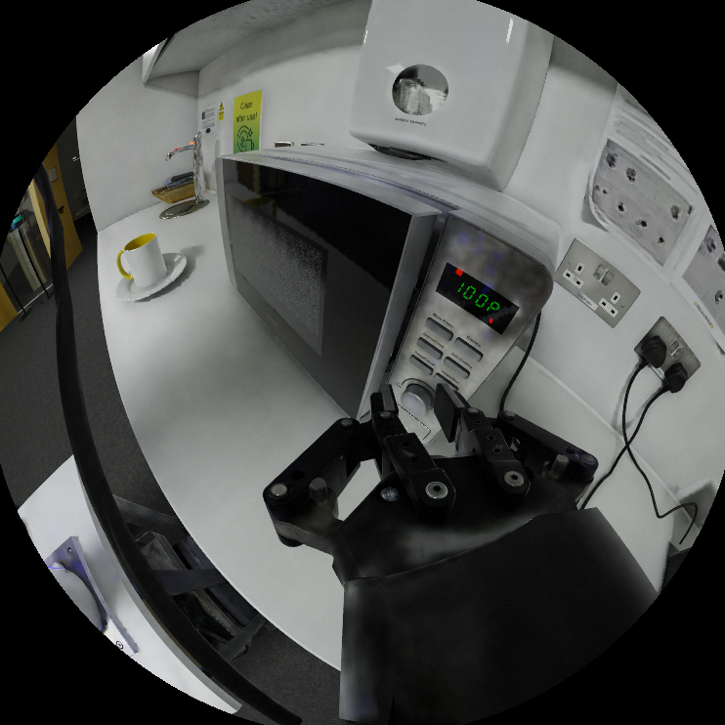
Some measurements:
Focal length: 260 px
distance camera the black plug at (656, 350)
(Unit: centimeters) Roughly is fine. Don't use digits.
twenty-three centimetres
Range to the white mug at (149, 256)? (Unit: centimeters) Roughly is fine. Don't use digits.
thirty-seven centimetres
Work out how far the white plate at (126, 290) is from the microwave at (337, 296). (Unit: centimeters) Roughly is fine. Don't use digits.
fifty-four centimetres
